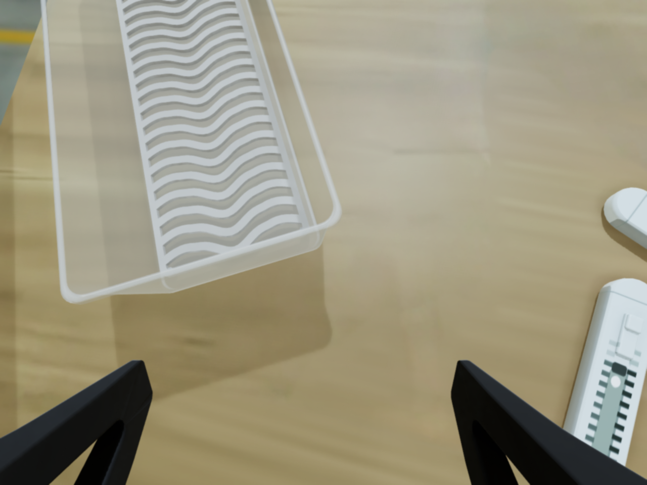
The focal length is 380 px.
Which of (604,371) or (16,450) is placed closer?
(16,450)

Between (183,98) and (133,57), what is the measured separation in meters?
0.051

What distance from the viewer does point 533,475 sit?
0.221 feet

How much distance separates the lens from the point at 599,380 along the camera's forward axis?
6.57 inches

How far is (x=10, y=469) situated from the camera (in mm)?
60

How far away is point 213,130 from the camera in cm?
22.3

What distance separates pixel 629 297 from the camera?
177mm

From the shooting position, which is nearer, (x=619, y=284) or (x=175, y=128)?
(x=619, y=284)

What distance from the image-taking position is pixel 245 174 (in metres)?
0.213

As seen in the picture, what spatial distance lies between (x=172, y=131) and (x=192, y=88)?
0.032 m

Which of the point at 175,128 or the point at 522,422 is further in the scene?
the point at 175,128

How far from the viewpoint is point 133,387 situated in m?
0.097

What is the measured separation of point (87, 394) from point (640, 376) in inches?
8.31

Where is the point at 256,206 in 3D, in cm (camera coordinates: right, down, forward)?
(-3.7, -2.0, 20.6)

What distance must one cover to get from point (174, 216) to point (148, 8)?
0.519 ft

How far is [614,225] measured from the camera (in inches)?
7.65

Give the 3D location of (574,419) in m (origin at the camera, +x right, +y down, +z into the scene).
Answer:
(0.110, 0.077, 0.165)
